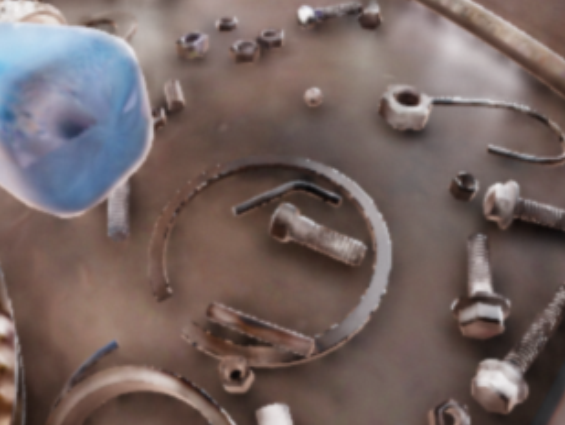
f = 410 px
line length point (139,158) to the steel bolt seen at (487,306): 0.069 m.
distant one of the blue handled screwdriver seen at (59,123), the steel bolt seen at (487,306): The steel bolt.
distance from camera to point (556,270): 0.089 m.
point (139,158) depth estimate: 0.046 m.
real distance point (556,270) to the blue handled screwdriver seen at (59,123): 0.109 m.
camera depth of point (485,295): 0.075 m.
range to point (456,323): 0.082 m.
